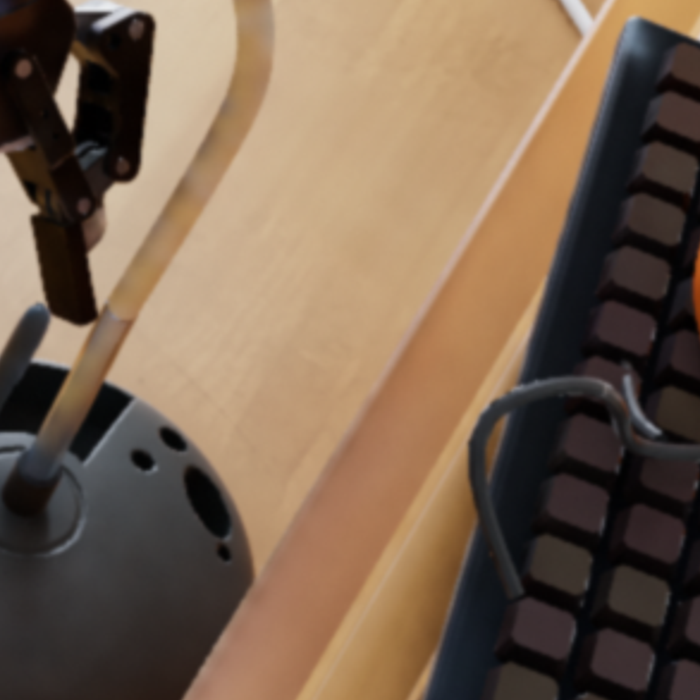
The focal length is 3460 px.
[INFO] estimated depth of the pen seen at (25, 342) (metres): 1.16
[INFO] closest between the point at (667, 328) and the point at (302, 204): point at (667, 328)
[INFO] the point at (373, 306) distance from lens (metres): 1.42
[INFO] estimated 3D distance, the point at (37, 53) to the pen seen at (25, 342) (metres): 0.10
